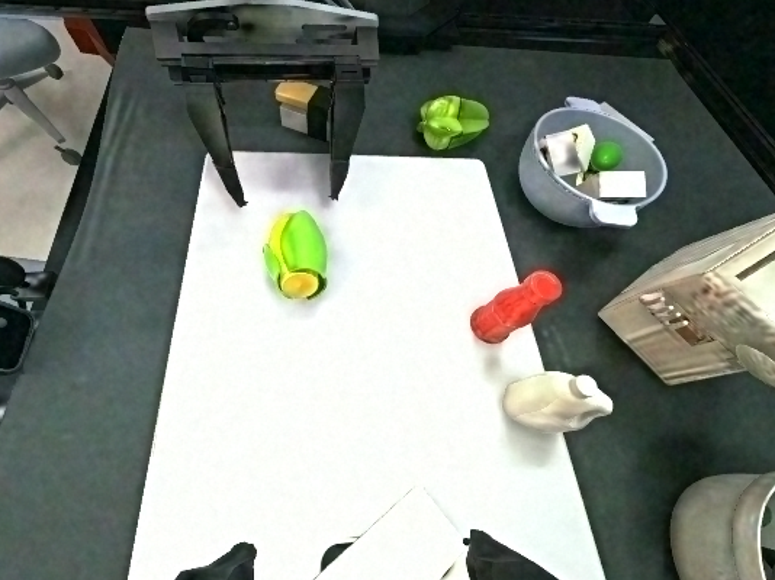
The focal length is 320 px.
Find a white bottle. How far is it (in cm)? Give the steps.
Location: (566, 396)
Edges: (502, 402), (612, 402)
Apparent size = 612 - 502 = 110 px
Physical size ≈ 6.5 cm
Depth = focal length × physical size / apparent size = 320 × 6.5 / 110 = 18.9 cm
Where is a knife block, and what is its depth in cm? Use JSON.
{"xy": [764, 280], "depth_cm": 17.1}
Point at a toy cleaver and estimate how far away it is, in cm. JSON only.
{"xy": [372, 567], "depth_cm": 18.7}
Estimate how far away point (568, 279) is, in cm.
29.3
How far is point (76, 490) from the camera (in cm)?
19.6
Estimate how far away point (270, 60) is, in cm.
22.4
